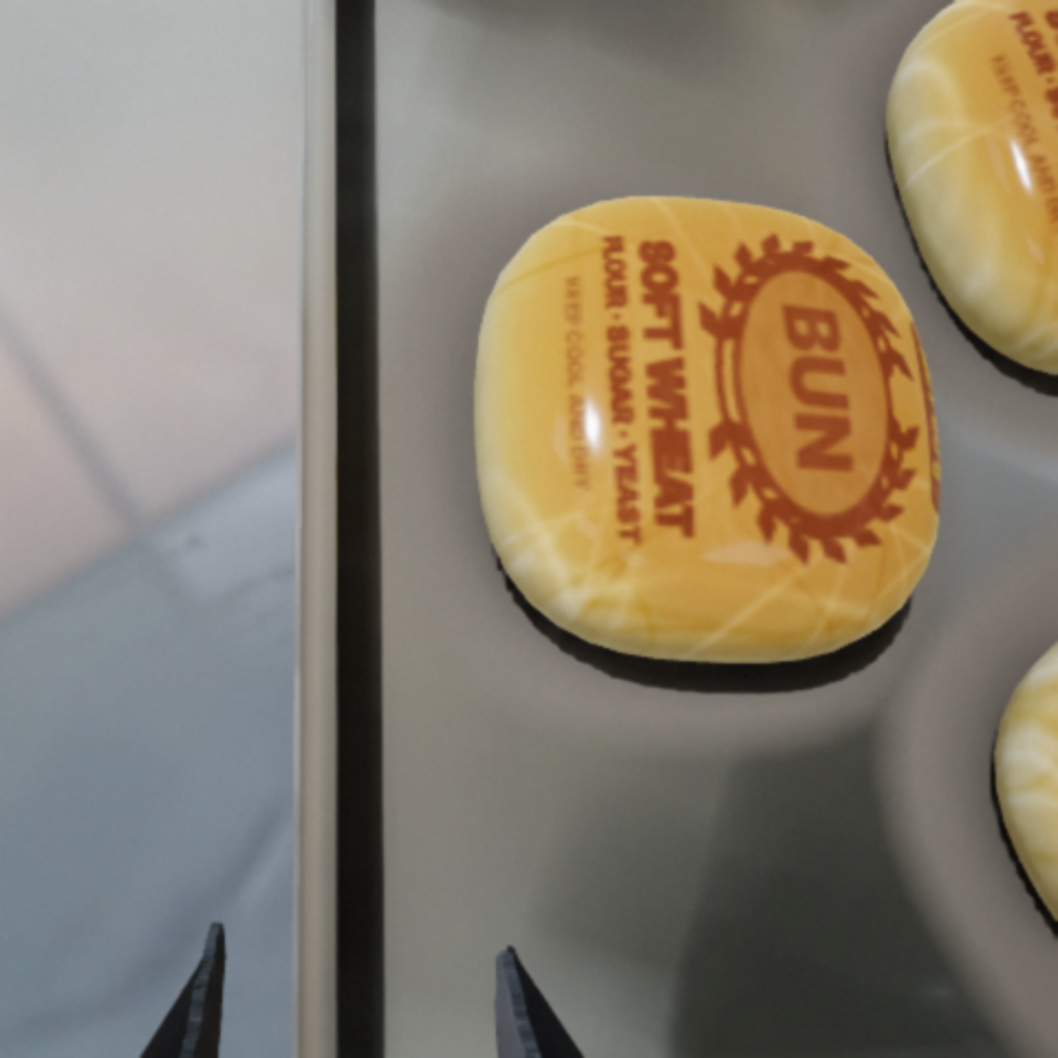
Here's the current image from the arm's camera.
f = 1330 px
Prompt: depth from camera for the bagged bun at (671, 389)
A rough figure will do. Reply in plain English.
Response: The camera is 10 in from the bagged bun at (671, 389).

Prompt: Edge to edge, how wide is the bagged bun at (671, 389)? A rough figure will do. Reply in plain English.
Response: Just about 4 in.

